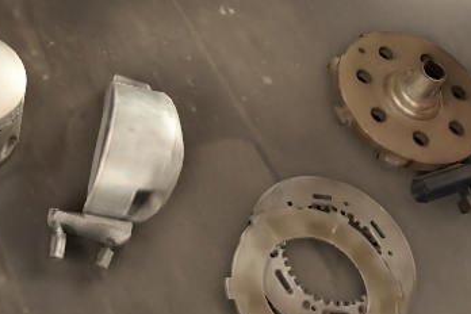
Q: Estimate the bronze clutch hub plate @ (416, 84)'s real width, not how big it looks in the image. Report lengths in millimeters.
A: 103 millimetres
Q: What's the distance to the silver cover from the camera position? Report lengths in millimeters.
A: 381 millimetres
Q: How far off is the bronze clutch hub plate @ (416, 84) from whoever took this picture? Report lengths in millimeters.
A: 474 millimetres
